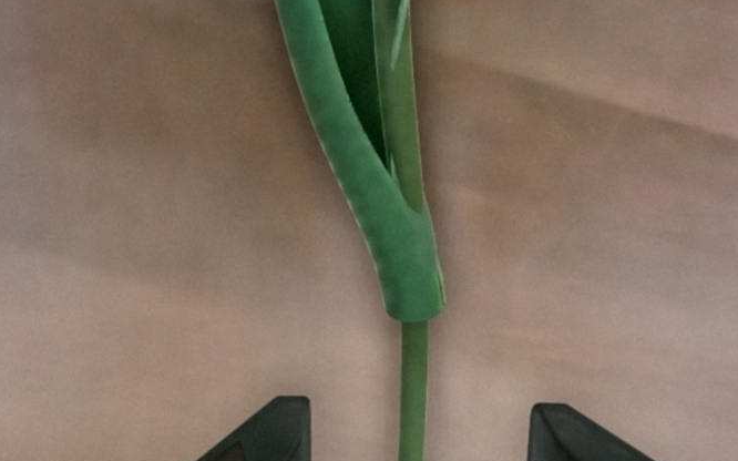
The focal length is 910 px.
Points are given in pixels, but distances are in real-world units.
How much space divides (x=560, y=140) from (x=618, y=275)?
23 mm

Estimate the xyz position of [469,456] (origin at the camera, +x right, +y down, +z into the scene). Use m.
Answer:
(0.016, 0.036, 0.143)

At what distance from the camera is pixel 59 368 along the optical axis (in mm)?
136

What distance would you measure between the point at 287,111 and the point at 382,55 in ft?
0.080

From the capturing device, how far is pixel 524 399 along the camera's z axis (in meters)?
0.138

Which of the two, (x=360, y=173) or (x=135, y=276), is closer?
(x=360, y=173)

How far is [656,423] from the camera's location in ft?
0.461

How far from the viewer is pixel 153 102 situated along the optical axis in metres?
0.118

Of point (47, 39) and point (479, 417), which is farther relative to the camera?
point (479, 417)

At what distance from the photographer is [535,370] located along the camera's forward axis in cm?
13.6

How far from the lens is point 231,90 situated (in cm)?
11.7

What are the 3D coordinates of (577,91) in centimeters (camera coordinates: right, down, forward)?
(2.7, -1.8, 11.7)

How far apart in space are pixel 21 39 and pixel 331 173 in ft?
0.140

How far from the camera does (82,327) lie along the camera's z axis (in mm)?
133

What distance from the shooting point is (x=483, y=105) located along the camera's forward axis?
118 millimetres

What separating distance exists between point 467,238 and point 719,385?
47 millimetres

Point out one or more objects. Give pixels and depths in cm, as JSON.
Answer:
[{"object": "tulip flower", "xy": [371, 84], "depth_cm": 10.5}]
